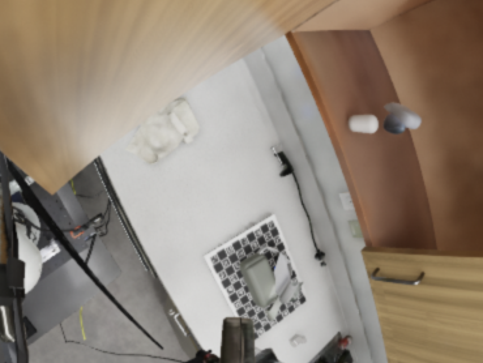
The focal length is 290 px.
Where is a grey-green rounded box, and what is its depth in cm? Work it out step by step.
Pixel: (257, 282)
Endpoints: (249, 256), (290, 301)
Size in the image = √((290 - 249)² + (301 - 256)²) = 61 px
Real size ≈ 19.9 cm
Distance = focal length × real size / size in the image = 290 × 19.9 / 61 = 94.6 cm
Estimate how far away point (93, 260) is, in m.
0.777
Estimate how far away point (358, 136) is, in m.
0.544
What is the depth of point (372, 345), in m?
1.194
